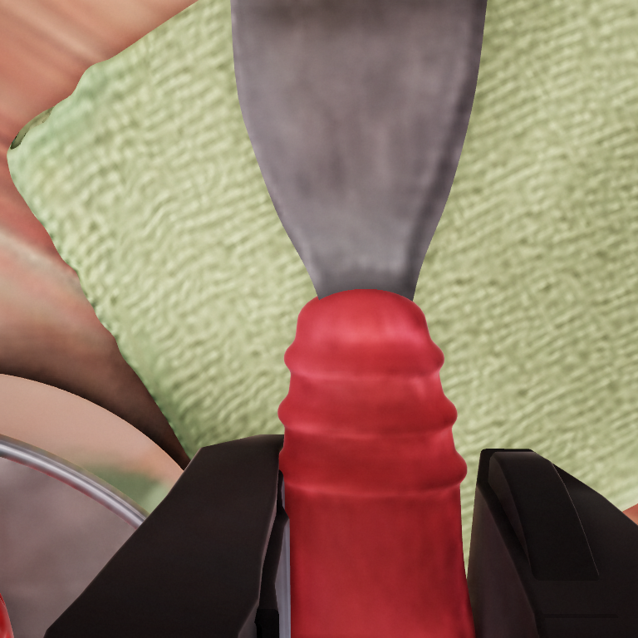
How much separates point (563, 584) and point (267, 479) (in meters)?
0.029

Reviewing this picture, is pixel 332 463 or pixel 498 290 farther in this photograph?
pixel 498 290

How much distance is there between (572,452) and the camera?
0.124 meters

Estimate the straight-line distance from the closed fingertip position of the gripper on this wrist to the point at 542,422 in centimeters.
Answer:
4.4

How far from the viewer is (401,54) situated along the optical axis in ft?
0.245

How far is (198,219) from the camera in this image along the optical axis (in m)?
0.111

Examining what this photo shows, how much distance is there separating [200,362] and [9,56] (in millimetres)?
52

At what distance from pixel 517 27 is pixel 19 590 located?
0.125 m

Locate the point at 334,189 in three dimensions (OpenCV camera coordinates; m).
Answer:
(0.002, -0.013, 0.077)

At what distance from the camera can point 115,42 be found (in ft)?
0.354

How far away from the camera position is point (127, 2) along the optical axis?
106 millimetres

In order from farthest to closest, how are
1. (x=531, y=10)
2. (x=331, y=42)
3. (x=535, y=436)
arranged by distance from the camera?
(x=535, y=436) > (x=531, y=10) > (x=331, y=42)

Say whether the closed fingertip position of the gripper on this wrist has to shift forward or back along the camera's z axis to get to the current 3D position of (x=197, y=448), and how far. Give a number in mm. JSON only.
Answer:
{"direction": "forward", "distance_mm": 32}

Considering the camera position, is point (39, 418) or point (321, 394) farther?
point (39, 418)

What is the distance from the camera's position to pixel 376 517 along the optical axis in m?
0.077

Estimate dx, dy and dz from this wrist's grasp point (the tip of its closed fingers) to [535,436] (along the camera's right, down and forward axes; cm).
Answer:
(2.8, -0.7, 3.2)

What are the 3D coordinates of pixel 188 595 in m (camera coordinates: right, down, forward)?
(-0.010, 0.021, 0.057)

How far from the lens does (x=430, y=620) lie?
7.8 cm

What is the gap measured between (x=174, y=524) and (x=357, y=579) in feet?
0.070

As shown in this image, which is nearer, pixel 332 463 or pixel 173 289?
pixel 332 463

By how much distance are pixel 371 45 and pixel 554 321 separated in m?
0.059

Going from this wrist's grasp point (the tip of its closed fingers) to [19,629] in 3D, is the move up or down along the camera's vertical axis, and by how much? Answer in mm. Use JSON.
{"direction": "down", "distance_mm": 32}

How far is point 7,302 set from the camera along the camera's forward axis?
0.121 metres

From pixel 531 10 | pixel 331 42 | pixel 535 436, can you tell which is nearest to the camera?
pixel 331 42

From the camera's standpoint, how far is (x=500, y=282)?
114 mm

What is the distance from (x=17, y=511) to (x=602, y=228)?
10.7 cm

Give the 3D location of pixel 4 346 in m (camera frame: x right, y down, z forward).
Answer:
(-0.051, 0.004, 0.123)
